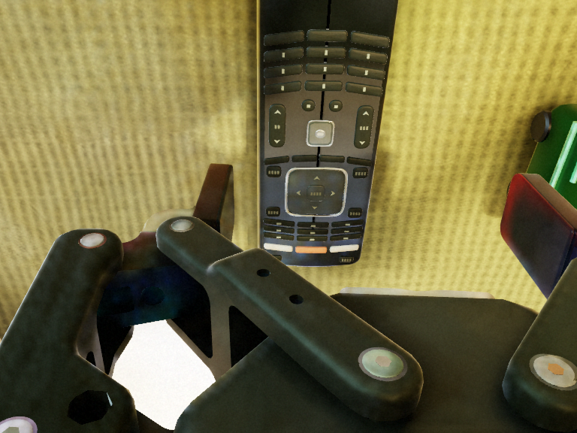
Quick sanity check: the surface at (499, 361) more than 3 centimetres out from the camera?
Yes.
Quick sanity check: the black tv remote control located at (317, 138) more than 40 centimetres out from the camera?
No.
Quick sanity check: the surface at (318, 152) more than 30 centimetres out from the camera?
No.
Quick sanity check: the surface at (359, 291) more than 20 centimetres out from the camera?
No.
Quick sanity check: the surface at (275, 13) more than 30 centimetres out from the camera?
No.
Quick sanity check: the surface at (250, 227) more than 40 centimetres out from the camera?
No.
